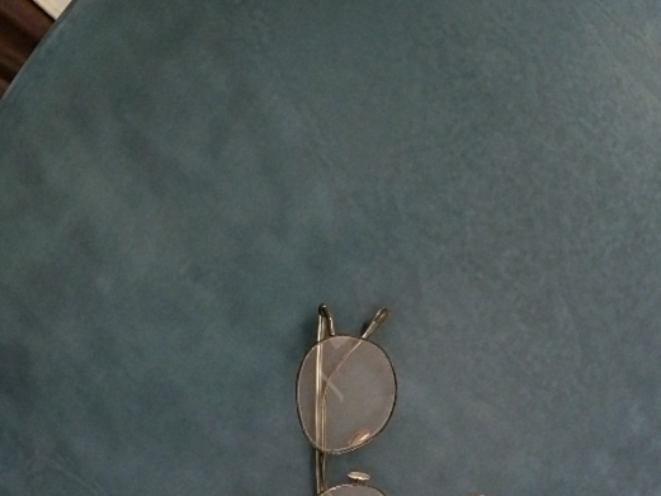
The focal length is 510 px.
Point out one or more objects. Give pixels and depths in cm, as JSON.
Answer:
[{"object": "glasses", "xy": [349, 365], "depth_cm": 21.6}]

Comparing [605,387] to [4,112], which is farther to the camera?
[4,112]

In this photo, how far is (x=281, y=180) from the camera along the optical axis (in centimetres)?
23.9

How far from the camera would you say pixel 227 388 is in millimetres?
234

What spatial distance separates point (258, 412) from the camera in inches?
9.19

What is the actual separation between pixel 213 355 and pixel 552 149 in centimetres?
19.7

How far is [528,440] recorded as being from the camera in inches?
8.98

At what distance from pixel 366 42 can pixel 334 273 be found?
0.385 feet

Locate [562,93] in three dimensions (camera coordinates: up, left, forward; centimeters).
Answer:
(8.2, -12.1, 23.8)

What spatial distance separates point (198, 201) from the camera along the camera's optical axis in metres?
0.240

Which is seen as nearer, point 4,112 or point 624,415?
point 624,415

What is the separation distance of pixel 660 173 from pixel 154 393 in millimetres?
291

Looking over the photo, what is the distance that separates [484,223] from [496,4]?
12.1cm

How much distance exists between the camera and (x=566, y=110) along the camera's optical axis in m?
0.237

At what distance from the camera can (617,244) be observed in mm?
232

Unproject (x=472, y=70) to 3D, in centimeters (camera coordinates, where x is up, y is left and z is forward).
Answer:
(9.0, -7.2, 24.0)

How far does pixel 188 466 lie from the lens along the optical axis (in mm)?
233
